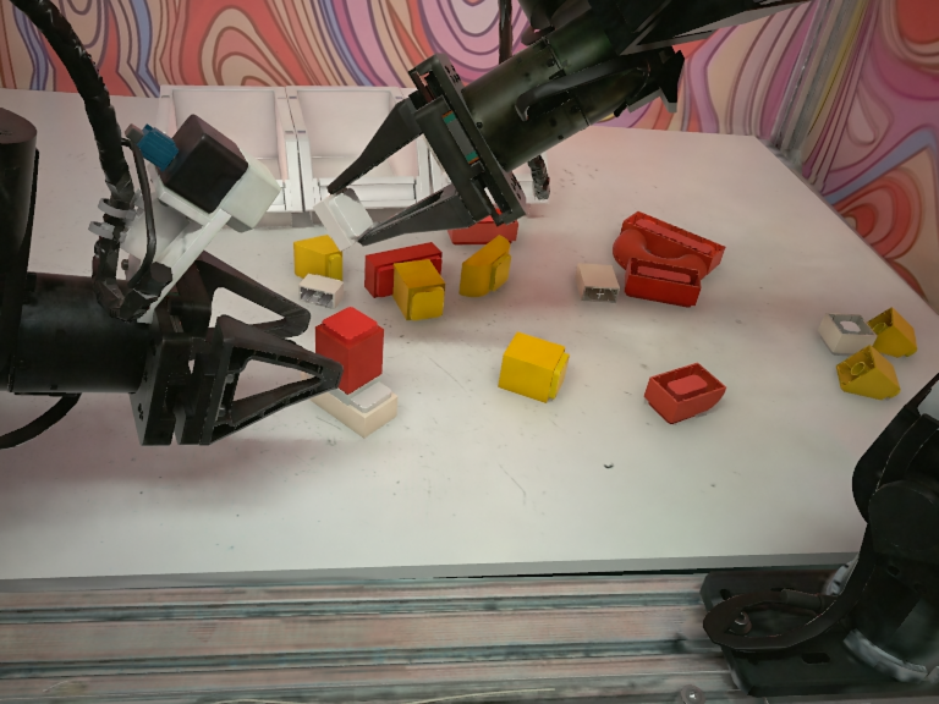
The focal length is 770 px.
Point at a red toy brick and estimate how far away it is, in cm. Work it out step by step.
Location: (687, 381)
Edge pixels: (649, 404), (719, 381)
Apparent size = √((719 − 649)² + (404 − 381)²) = 74 px
Actual size ≈ 5.4 cm
Depth = focal length × actual size / apparent size = 770 × 5.4 / 74 = 56.2 cm
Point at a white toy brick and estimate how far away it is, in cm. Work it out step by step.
Location: (588, 278)
Edge pixels: (576, 281), (618, 284)
Apparent size = √((618 − 576)² + (284 − 281)²) = 42 px
Actual size ≈ 3.8 cm
Depth = focal length × actual size / apparent size = 770 × 3.8 / 42 = 69.7 cm
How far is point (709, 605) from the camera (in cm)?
43.2
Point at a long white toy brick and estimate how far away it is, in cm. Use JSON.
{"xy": [384, 401], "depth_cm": 52.2}
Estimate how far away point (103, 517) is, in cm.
44.6
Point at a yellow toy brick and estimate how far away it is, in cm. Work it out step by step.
Location: (521, 372)
Edge pixels: (524, 395), (542, 339)
Apparent size = √((542 − 524)² + (395 − 339)²) = 59 px
Actual size ≈ 4.4 cm
Depth = focal length × actual size / apparent size = 770 × 4.4 / 59 = 57.4 cm
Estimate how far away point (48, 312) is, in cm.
34.8
